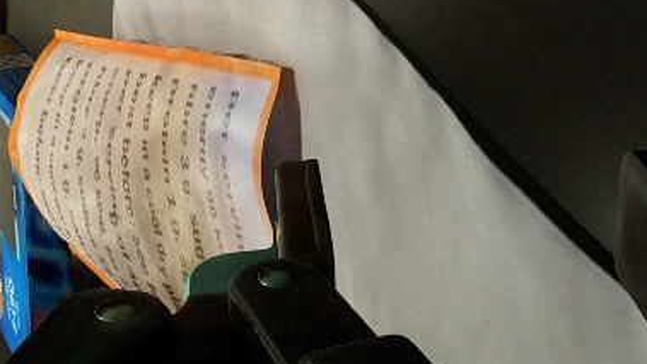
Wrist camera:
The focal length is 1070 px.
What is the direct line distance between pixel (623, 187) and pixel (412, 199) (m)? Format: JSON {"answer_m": 0.159}
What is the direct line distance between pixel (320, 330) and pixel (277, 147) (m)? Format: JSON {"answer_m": 0.291}
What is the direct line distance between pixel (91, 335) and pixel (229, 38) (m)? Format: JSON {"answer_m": 0.317}
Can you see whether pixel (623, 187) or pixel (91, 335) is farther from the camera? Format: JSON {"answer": "pixel (623, 187)"}
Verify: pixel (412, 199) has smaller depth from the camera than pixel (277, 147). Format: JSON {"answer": true}
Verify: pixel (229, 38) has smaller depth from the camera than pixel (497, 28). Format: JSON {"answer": false}
